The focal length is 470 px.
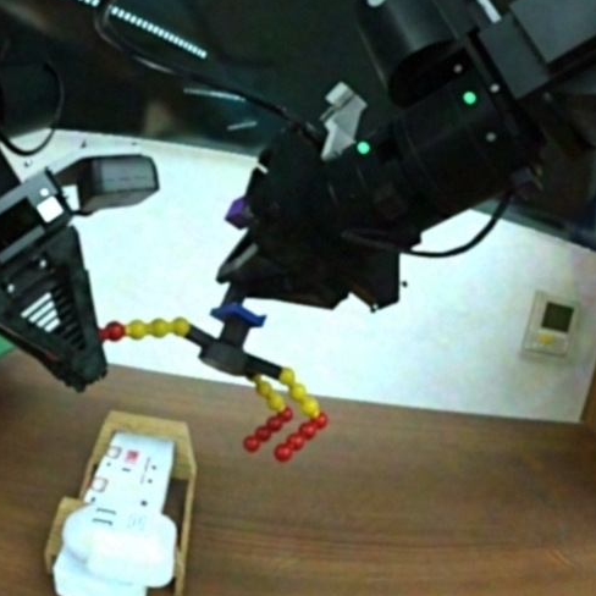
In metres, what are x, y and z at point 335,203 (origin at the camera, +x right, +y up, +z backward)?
(0.018, 0.046, -0.224)

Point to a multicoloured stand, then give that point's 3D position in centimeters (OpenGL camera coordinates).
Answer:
[228, 345], at (-4.3, -2.9, -28.6)

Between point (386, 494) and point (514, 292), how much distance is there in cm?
49.4

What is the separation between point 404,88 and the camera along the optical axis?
21.9cm

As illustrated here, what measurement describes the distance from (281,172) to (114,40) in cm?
10.3

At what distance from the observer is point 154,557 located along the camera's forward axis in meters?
0.240

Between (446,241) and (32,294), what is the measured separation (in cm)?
70.2

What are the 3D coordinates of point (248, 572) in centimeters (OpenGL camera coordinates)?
(-4.1, -23.2, -34.9)

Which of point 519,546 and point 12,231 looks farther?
point 519,546

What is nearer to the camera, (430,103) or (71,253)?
(430,103)

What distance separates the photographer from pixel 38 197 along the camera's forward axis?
0.189 m

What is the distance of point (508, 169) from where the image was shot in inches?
7.06

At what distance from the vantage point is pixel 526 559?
412 mm

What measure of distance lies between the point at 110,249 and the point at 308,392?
41.6 cm

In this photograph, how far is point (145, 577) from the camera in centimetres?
23.8

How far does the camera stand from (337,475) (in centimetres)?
54.6

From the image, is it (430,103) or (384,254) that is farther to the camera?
(384,254)

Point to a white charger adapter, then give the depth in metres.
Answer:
(144, 542), 0.242 metres

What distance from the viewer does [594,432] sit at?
853mm
